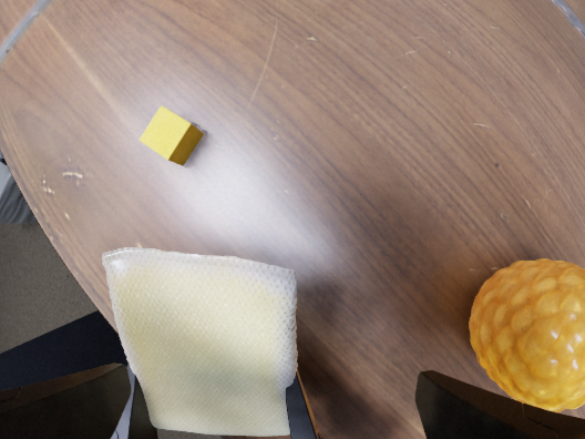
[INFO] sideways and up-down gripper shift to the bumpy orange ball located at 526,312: Right 118 mm, up 4 mm.
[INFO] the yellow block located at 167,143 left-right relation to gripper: Left.
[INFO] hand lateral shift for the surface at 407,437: Right 89 mm.
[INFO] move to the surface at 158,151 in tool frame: Left 71 mm, up 85 mm, forward 94 mm.
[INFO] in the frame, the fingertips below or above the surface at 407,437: Above.
